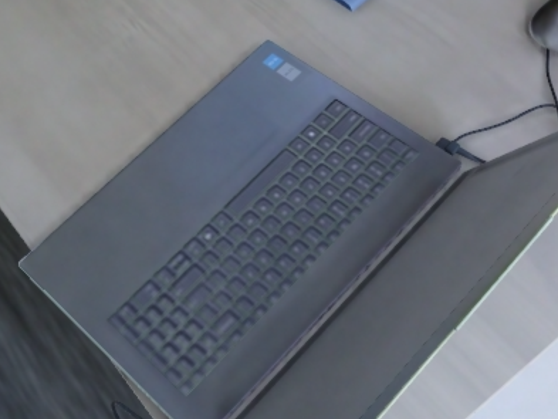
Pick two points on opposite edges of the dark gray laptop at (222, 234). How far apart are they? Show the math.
True span ≈ 35.9 cm
Opposite edges: (109, 356), (354, 93)
Span in the image = √((354 - 109)² + (356 - 93)²) = 359 px
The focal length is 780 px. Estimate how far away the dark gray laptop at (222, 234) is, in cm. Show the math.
Depth = focal length × true span / span in the image = 780 × 35.9 / 359 = 78.0 cm
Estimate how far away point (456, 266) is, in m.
0.537
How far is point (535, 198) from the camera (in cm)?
52.5
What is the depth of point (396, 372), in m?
0.462
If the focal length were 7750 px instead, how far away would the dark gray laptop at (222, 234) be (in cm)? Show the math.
Depth = focal length × true span / span in the image = 7750 × 35.9 / 359 = 775.0 cm
